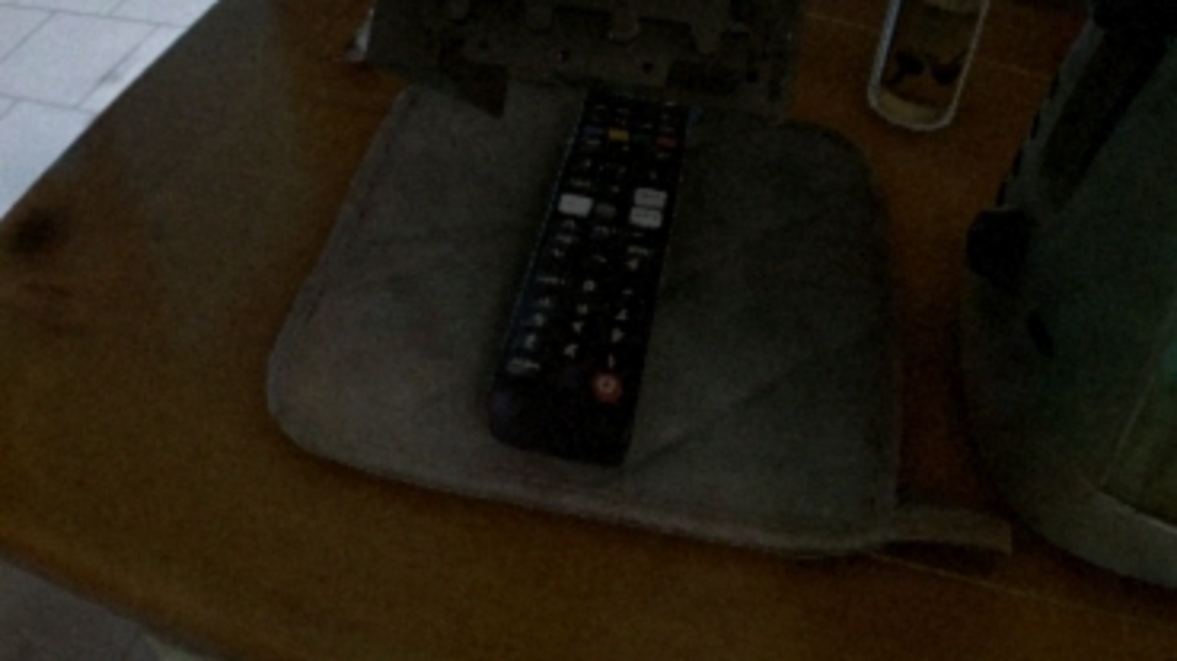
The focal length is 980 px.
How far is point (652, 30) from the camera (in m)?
0.225
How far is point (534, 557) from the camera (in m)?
0.283
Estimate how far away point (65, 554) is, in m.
0.283
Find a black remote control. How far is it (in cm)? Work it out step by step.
Pixel: (588, 241)
Endpoints: (529, 264), (659, 290)
Apparent size = sqrt((659 - 529)^2 + (290 - 264)^2) = 133 px
Actual size ≈ 4.2 cm
Distance = focal length * actual size / apparent size = 980 * 4.2 / 133 = 30.9 cm
